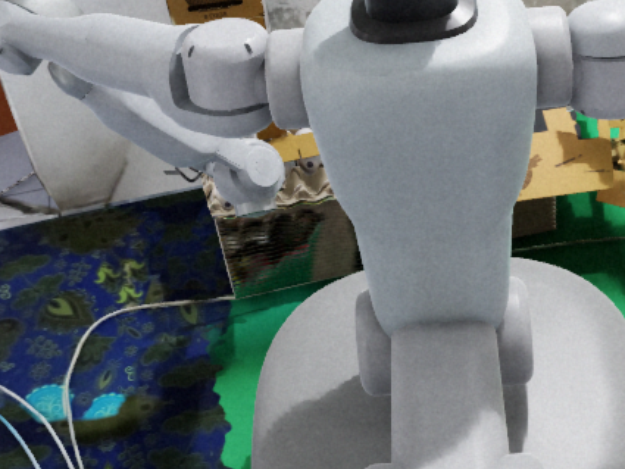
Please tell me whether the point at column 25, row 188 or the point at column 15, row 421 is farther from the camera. point at column 25, row 188
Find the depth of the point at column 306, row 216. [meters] 2.21
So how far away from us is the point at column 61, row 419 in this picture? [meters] 2.18
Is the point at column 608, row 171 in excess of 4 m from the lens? No
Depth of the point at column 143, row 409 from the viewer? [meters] 2.17
